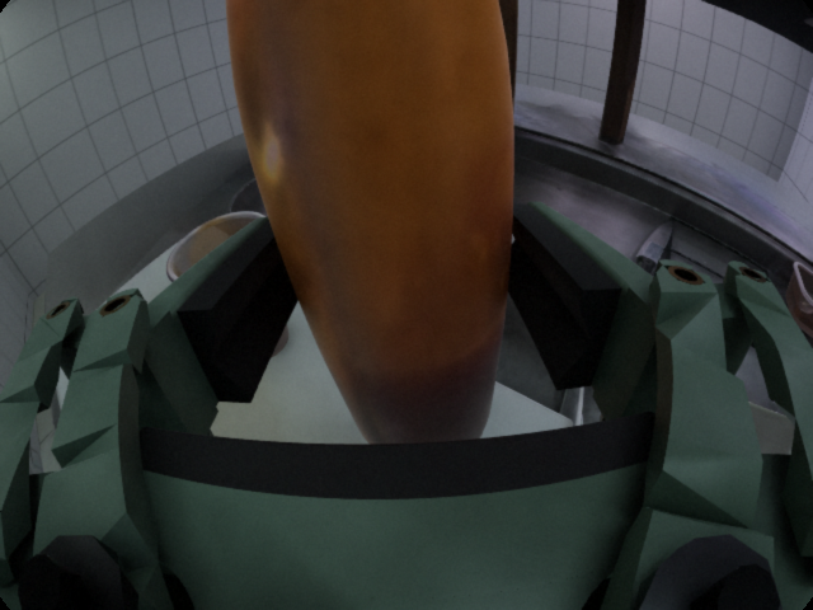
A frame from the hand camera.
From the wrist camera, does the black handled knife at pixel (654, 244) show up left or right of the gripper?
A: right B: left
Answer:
A
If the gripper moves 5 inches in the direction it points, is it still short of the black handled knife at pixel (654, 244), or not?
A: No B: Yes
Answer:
B
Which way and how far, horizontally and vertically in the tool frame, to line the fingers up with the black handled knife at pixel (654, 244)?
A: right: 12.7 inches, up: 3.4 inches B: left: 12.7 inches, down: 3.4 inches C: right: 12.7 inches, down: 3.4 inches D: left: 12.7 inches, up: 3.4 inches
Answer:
C
